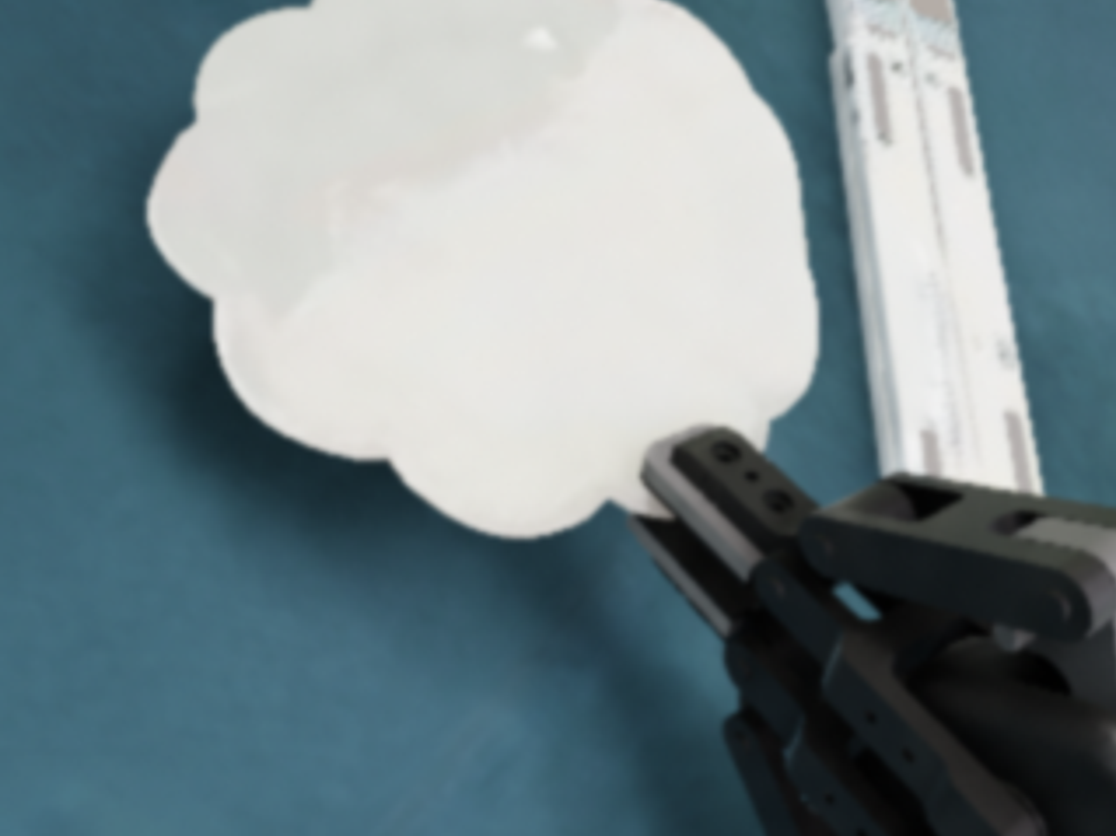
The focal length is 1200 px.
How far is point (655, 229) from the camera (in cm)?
30.5
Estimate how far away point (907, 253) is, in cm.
43.3
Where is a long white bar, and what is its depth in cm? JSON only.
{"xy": [921, 110], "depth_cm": 47.5}
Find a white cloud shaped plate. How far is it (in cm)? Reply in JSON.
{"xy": [498, 344], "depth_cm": 26.9}
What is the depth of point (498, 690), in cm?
31.0
